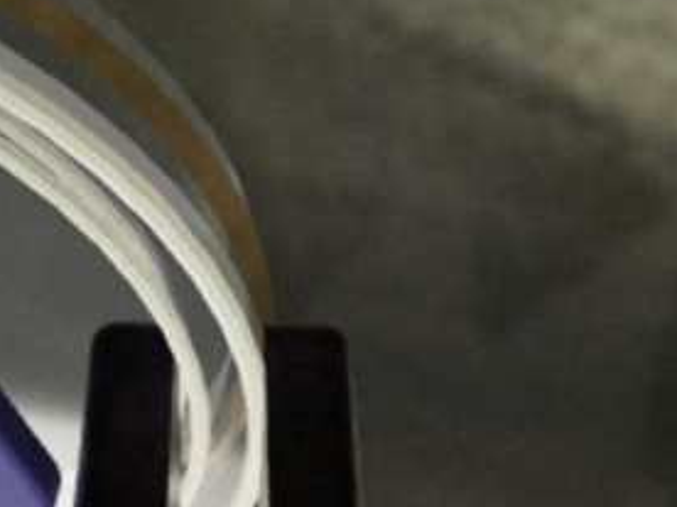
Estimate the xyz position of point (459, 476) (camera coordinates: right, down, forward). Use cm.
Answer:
(1.9, 3.4, 22.4)

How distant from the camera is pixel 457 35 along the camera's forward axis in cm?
27.4

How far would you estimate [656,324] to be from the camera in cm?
25.2

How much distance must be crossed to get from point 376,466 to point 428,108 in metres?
0.074

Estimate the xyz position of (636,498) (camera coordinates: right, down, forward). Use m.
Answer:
(0.047, 0.039, 0.231)

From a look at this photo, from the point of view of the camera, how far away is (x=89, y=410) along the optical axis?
11.3cm

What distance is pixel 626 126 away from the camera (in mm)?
275

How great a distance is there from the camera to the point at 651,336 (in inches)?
9.84

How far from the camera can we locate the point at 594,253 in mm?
257

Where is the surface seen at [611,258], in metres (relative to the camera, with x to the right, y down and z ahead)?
(0.048, 0.001, 0.257)

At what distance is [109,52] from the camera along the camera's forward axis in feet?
0.364

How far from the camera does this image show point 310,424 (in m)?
0.112

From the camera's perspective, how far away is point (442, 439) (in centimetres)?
22.7

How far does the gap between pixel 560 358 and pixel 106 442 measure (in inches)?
5.61
